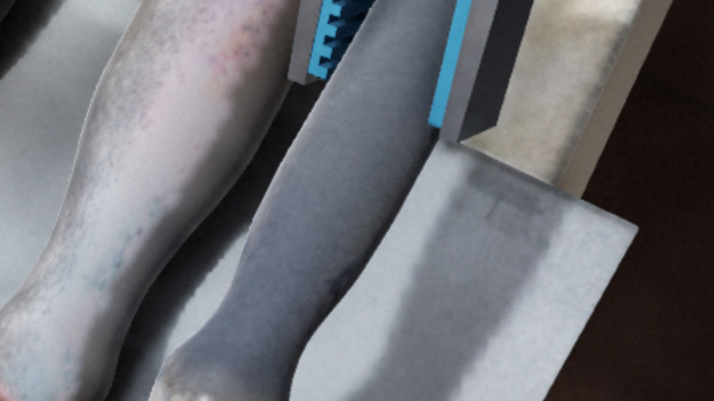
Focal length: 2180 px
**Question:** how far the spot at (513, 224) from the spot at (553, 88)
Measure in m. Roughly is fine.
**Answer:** 0.03 m

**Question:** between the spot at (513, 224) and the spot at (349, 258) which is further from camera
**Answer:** The spot at (513, 224)

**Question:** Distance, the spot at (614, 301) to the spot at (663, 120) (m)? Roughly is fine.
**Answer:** 0.11 m

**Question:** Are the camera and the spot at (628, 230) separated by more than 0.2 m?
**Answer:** Yes

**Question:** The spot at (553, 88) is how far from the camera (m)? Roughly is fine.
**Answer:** 0.47 m

